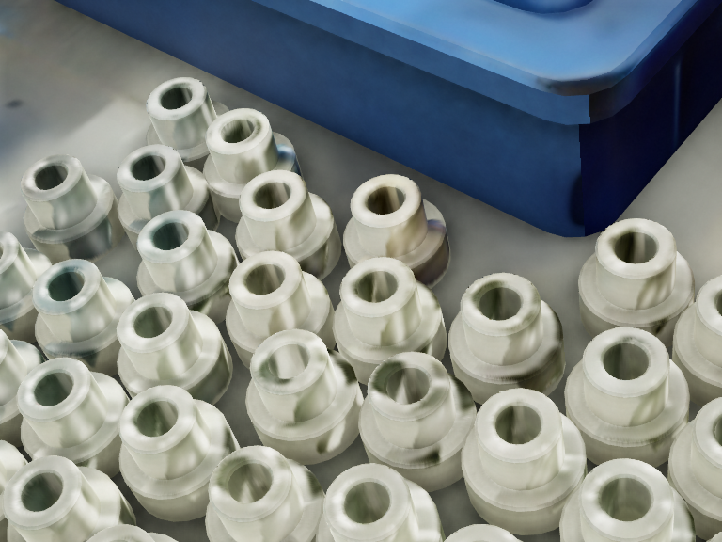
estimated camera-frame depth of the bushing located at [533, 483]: 25.7 cm.
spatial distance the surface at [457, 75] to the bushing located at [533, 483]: 10.0 cm.
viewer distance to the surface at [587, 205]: 31.0 cm.
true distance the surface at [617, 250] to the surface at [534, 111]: 4.5 cm.
